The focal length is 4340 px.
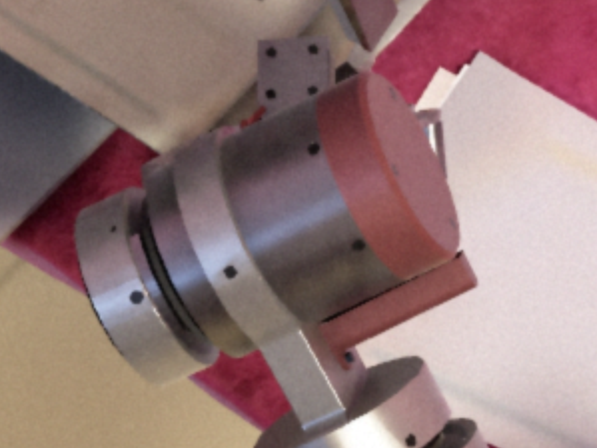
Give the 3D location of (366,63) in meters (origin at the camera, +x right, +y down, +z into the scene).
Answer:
(0.028, -0.065, 1.762)

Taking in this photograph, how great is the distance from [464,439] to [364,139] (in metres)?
0.118

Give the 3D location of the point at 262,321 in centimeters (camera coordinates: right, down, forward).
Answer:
(-1.1, 3.0, 135.6)

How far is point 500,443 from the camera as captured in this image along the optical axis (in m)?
1.819

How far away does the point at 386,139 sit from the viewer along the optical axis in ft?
4.417

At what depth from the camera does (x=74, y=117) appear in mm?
1906

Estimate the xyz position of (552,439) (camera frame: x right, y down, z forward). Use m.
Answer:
(0.106, 0.090, 1.819)

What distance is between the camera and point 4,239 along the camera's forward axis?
187.9 cm

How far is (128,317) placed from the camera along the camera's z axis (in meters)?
1.362

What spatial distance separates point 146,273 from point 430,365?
0.492 m

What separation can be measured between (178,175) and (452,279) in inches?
3.64

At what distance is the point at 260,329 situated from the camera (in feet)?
4.457

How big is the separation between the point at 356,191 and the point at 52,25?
54.7 cm

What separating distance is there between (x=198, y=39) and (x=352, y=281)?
20.44 inches

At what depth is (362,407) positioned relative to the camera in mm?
1373

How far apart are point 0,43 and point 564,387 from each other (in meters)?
0.282

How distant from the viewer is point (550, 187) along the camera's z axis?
1884mm

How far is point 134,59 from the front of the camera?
73.00 inches
